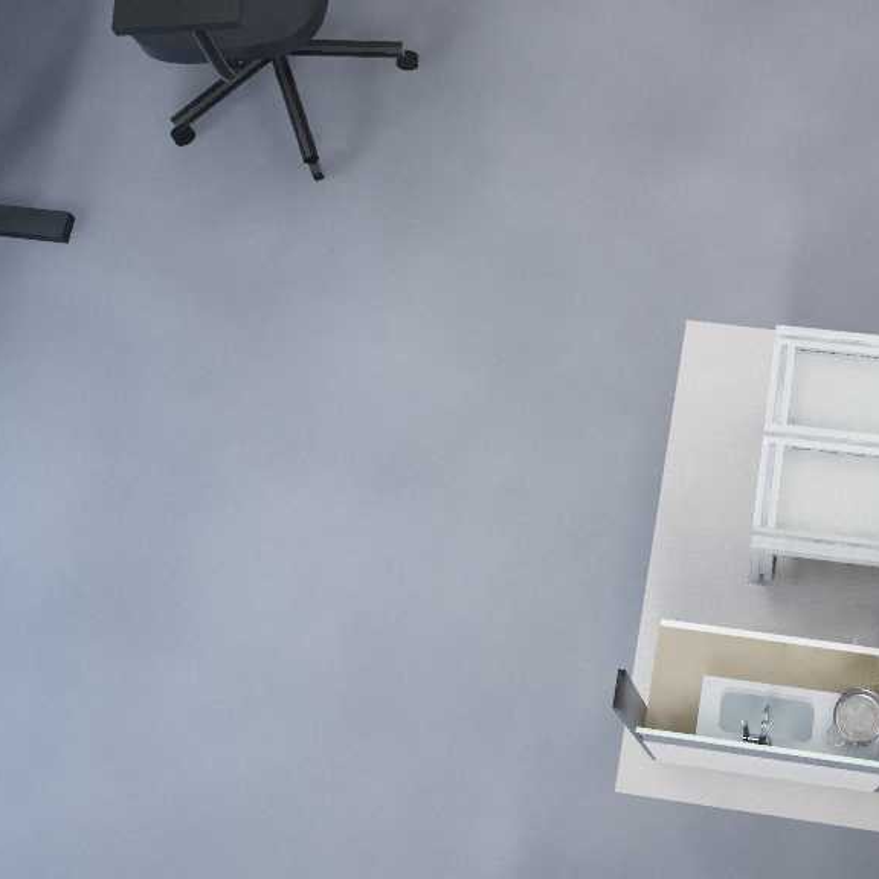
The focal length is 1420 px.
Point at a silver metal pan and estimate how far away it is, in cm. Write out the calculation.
Position in the image: (853, 711)
Endpoints: (859, 686), (859, 746)
Span in the image = 746 - 686 = 60 px
True span ≈ 10.1 cm
Distance from the camera = focal length · true span / span in the image = 1420 · 10.1 / 60 = 239.0 cm
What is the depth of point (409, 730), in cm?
300.4
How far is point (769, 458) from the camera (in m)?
2.617
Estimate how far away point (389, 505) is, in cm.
315.6
